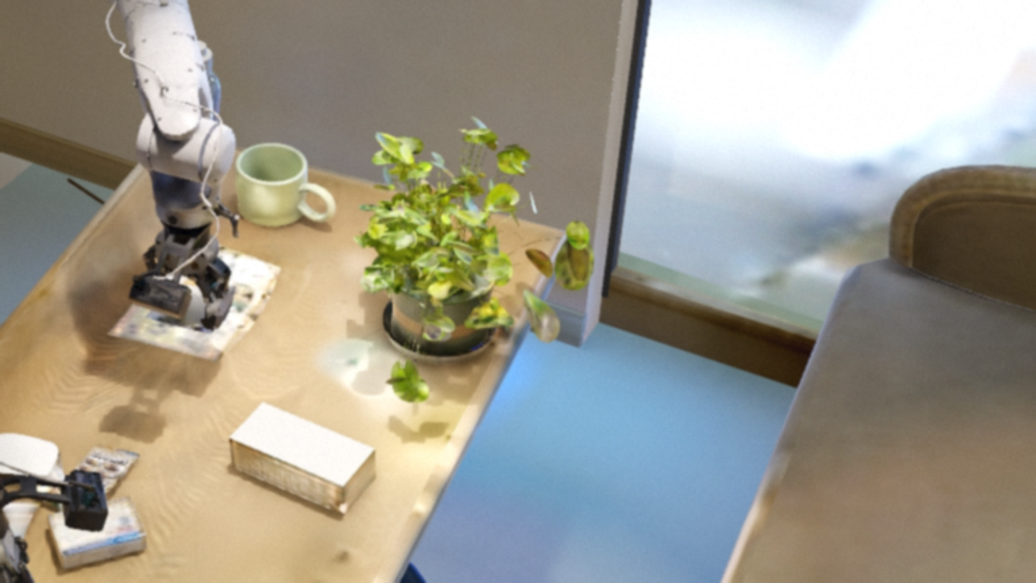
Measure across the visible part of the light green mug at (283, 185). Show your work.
Real size ≈ 11.9 cm
Opposite edges: (279, 144), (288, 223)
Apparent size = √((288 - 279)² + (223 - 144)²) = 80 px
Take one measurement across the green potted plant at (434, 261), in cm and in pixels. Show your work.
Real size ≈ 27.3 cm
Opposite edges: (431, 353), (439, 155)
Apparent size = √((439 - 431)² + (353 - 155)²) = 198 px
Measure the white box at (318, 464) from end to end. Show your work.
Real size ≈ 17.6 cm
Opposite edges: (237, 429), (369, 486)
Apparent size = √((369 - 237)² + (486 - 429)²) = 144 px
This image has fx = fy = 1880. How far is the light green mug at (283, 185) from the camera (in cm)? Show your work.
Depth = focal length · real size / apparent size = 1880 · 11.9 / 80 = 279.6 cm
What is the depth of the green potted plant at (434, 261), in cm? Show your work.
Depth = focal length · real size / apparent size = 1880 · 27.3 / 198 = 259.2 cm
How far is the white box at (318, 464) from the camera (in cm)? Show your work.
Depth = focal length · real size / apparent size = 1880 · 17.6 / 144 = 229.8 cm
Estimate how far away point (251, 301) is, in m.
2.57
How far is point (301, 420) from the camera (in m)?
2.33
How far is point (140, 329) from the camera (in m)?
2.51
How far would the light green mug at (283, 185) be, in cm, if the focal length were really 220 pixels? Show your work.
Depth = focal length · real size / apparent size = 220 · 11.9 / 80 = 32.7 cm
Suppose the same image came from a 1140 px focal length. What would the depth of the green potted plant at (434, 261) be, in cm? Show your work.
Depth = focal length · real size / apparent size = 1140 · 27.3 / 198 = 157.2 cm
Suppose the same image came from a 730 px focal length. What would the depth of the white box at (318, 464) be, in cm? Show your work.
Depth = focal length · real size / apparent size = 730 · 17.6 / 144 = 89.2 cm
